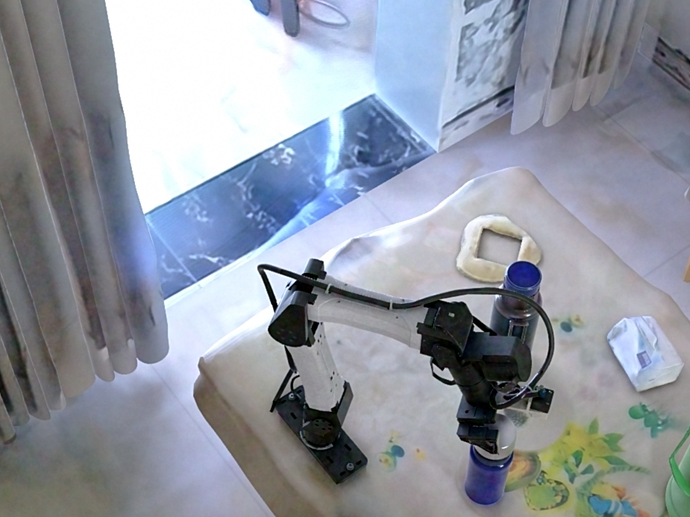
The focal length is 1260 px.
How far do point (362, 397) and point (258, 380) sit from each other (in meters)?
0.198

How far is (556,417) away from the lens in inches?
91.31

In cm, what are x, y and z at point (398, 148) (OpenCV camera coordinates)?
(16.1, -33.1, 376.5)

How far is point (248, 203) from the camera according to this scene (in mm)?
3630

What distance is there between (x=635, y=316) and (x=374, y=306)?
0.778m

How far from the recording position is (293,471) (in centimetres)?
224.7

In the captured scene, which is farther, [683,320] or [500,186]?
[500,186]

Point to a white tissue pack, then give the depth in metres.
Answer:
(654, 351), 2.334 metres

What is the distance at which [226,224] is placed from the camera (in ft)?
11.755

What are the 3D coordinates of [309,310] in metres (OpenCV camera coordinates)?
(-0.054, 0.079, 1.903)

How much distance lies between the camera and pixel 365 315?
1882 millimetres

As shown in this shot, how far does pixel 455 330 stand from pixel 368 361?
21.57 inches

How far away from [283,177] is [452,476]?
1.618 m

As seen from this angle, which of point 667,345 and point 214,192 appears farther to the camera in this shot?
point 214,192

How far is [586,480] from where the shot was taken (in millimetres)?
2243

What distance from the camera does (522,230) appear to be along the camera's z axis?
2.576 m

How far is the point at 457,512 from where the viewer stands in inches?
86.80

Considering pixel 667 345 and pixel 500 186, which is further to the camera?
pixel 500 186
